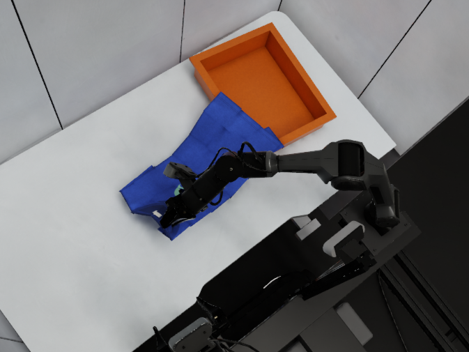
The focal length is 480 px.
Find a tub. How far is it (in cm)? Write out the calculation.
Position in the image: (250, 58)
Edge pixels: (227, 41), (296, 141)
Span in the image = sqrt((296 - 227)^2 + (141 - 41)^2) = 121 px
Physical span ≈ 35.9 cm
Depth = focal length * physical span / span in the image = 480 * 35.9 / 121 = 142.4 cm
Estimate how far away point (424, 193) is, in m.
2.32
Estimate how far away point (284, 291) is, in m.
1.89
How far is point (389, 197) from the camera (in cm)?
115.5
